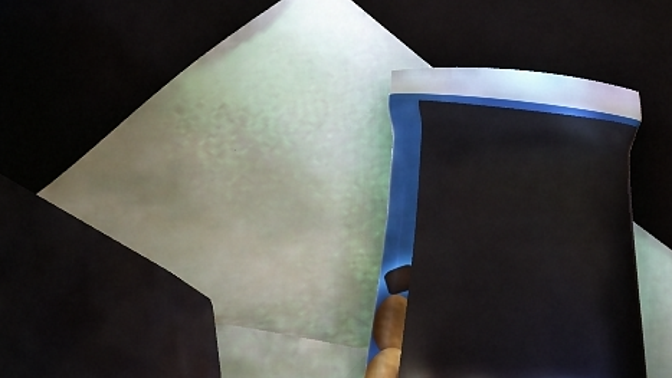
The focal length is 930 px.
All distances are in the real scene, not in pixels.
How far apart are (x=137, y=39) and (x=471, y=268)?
104mm

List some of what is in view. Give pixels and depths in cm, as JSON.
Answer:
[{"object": "snack bar wrapper", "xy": [502, 362], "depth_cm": 14.2}]

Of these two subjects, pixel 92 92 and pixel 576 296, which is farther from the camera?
pixel 92 92

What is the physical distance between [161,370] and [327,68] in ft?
0.41

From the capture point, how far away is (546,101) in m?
0.18

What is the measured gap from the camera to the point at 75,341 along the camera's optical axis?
67 mm

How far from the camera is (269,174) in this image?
0.19 metres

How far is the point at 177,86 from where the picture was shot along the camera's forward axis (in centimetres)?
20.2

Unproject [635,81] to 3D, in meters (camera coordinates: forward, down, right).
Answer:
(0.198, -0.023, 0.065)

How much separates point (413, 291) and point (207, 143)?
6.3cm

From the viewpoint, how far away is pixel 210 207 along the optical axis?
0.609ft

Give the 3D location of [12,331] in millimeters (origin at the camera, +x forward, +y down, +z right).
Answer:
(58, 9, -19)

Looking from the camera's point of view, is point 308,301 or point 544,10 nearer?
point 308,301

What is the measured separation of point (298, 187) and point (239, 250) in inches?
0.74

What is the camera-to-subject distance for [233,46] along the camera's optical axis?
0.21m

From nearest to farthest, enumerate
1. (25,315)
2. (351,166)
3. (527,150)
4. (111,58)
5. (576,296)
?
(25,315) → (576,296) → (527,150) → (351,166) → (111,58)

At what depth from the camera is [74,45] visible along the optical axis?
0.716 ft

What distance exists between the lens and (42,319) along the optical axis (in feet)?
0.20
